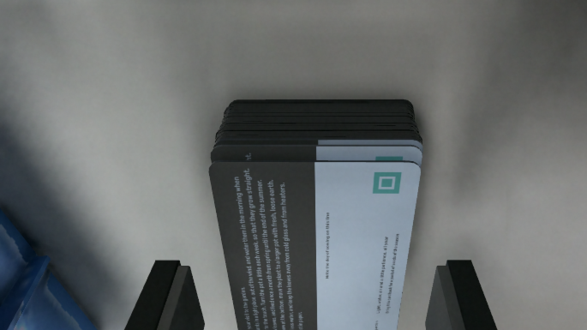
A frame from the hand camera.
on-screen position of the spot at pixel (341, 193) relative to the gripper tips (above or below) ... above
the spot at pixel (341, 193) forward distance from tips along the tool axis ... 0.7 cm
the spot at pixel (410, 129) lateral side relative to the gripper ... right
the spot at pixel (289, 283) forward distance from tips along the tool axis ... 0.8 cm
